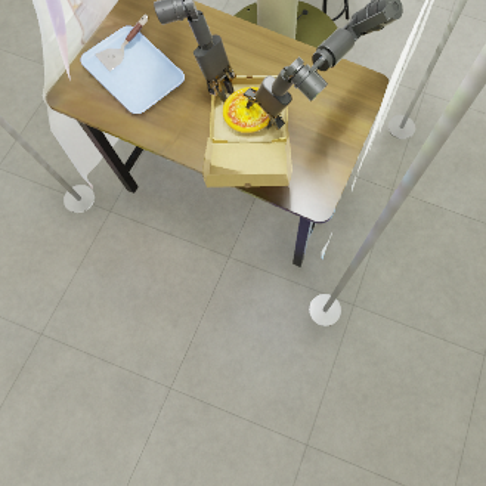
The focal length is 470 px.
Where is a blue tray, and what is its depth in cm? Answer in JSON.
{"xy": [144, 61], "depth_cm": 161.9}
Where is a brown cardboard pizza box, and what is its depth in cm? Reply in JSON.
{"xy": [262, 158], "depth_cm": 141.6}
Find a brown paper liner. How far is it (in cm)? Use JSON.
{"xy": [232, 136], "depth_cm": 152.4}
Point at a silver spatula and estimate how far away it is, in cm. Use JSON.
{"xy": [105, 55], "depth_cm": 161.7}
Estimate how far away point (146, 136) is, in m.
1.52
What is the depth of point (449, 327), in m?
2.08
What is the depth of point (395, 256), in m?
2.19
